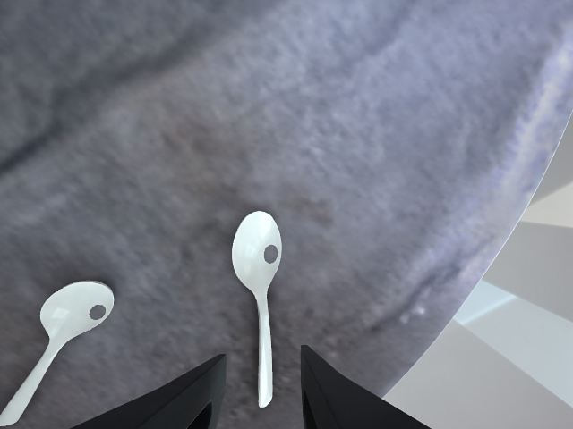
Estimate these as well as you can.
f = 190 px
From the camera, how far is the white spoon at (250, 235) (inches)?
4.9 inches.
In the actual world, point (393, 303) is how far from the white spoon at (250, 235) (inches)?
4.5 inches.
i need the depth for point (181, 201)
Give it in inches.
5.1 inches.
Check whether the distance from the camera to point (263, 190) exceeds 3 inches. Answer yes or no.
Yes.
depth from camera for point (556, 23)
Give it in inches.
4.6 inches.
